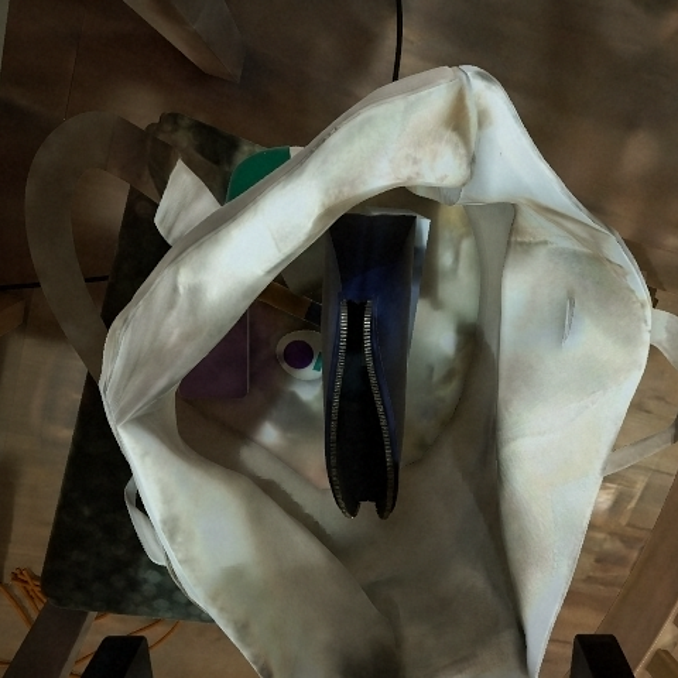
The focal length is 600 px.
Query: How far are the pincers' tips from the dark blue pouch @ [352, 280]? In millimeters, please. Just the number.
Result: 211
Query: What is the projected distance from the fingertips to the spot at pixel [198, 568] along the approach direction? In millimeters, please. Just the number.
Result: 88
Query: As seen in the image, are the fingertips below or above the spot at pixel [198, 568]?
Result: below
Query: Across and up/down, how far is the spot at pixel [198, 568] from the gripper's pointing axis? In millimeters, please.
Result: left: 64 and down: 49
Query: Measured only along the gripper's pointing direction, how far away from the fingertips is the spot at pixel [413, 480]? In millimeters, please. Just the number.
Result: 339
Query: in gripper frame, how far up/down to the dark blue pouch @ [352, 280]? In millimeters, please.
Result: up: 36
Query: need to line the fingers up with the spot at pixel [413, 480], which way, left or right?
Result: right
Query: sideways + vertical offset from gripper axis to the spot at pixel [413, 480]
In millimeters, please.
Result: right: 27 and down: 153
